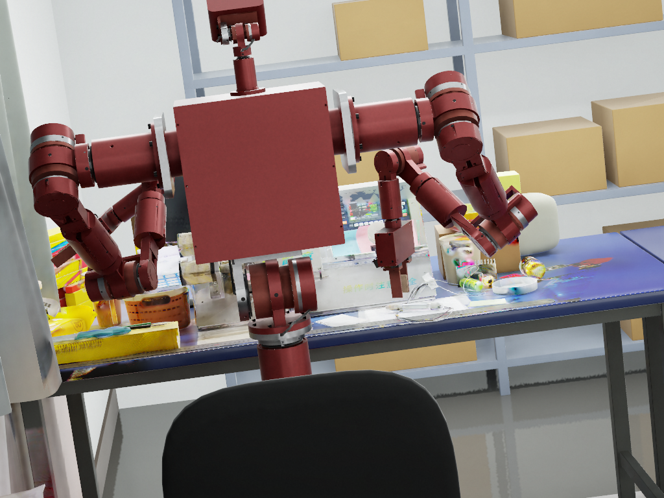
1. Along the viewing direction, how far away is the long yellow block at (89, 349)?
(1) 4.66 m
(2) 1.38 m
(3) 3.11 m
(4) 2.08 m
3
2. Distance of the spot at pixel (565, 253) from the lens?
(1) 3.61 m
(2) 6.16 m
1
3. checking depth order, the spot at pixel (397, 387) or the white round bowl at (528, 286) nearer the camera?
(1) the spot at pixel (397, 387)
(2) the white round bowl at (528, 286)
1
4. What's the distance from my viewpoint to the spot at pixel (351, 383)?
(1) 1.93 m
(2) 0.56 m
(3) 0.31 m
(4) 1.04 m
1
